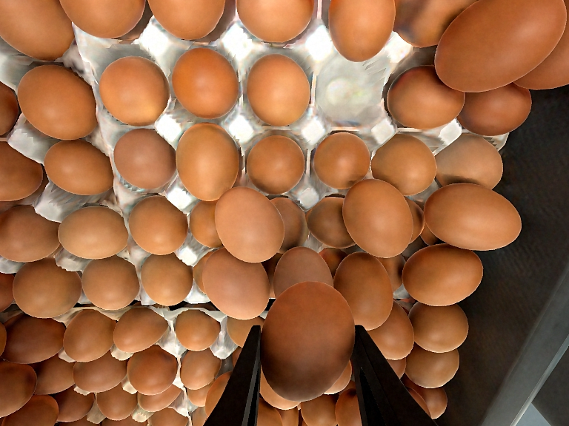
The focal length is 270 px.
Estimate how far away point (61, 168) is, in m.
0.177
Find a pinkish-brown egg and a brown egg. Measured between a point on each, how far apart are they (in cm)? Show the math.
Pinkish-brown egg: at (137, 154), depth ≈ 17.3 cm
Brown egg: at (305, 339), depth ≈ 9.5 cm
Difference in the image plane ≈ 13.2 cm
Depth difference = 17.3 − 9.5 = 7.8 cm
Distance = √(difference in the image plane² + depth difference²) = √(13.2² + 7.8²) = 15.3 cm
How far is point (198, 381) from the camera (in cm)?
26.6
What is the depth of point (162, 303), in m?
0.216
